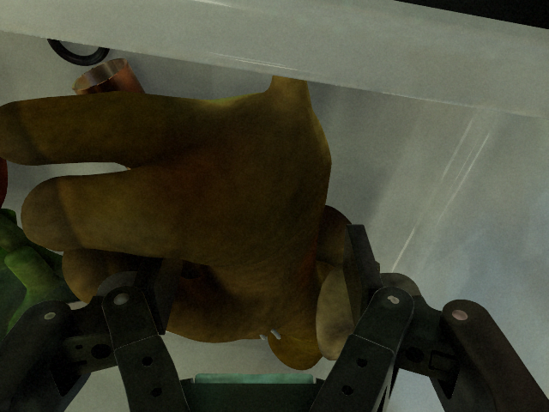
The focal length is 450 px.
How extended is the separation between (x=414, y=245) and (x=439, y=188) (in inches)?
1.56

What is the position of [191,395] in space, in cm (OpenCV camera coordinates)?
(-2.0, 4.5, 10.8)

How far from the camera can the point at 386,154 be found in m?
0.21

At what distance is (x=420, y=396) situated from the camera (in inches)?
9.66

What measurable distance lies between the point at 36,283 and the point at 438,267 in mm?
194

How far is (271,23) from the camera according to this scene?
7.3cm

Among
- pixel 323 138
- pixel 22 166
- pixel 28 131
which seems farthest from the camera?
pixel 22 166

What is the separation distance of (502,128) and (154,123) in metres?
0.14

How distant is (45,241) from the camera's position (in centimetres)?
14.5

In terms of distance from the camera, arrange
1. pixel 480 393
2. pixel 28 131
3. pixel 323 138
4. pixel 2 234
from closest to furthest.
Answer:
pixel 480 393 < pixel 28 131 < pixel 323 138 < pixel 2 234

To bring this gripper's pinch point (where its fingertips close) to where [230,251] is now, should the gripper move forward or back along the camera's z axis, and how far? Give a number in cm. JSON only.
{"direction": "back", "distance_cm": 4.4}

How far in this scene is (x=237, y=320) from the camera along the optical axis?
19.3 cm

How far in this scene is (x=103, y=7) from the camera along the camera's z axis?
0.07 metres

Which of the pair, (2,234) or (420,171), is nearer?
(2,234)

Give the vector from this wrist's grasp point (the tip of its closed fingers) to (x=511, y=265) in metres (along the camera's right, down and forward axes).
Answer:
(0.101, 0.013, 0.001)

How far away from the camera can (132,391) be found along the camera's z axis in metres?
0.10

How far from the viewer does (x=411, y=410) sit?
254mm

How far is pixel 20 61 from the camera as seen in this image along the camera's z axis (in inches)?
7.16

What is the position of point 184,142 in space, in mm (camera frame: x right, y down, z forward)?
(-31, -22, 156)

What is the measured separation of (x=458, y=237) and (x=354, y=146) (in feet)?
0.22

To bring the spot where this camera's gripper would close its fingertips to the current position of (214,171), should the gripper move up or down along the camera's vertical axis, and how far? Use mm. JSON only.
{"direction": "up", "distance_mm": 22}

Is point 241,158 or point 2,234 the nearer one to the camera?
point 241,158

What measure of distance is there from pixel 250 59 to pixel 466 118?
0.15m

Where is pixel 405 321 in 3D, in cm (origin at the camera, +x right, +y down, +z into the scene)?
(3.6, 3.2, 12.5)

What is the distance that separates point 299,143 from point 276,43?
0.08 m

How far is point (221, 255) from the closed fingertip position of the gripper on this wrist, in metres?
0.04

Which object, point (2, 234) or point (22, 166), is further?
point (22, 166)
